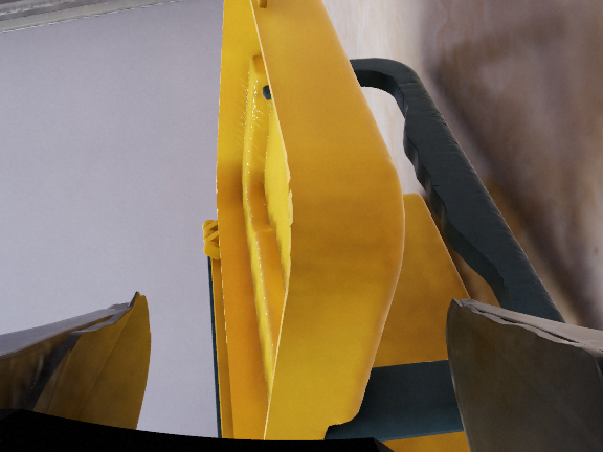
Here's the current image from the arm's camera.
What distance separates pixel (66, 261) from the camera? (in inches) Answer: Approx. 35.1 inches.
What is the depth value of pixel (139, 41)? (in inches) Answer: Approx. 33.4 inches.
How far does the camera sit from pixel (290, 344)? (in inches) Answer: Approx. 5.8 inches.
depth check: pixel (507, 278) vs pixel (493, 181), which is farther Answer: Pixel (493, 181).
How far would I have to move to get from pixel (493, 181) to pixel (424, 265) in a straight line? (in inches) Answer: Approx. 3.5 inches.
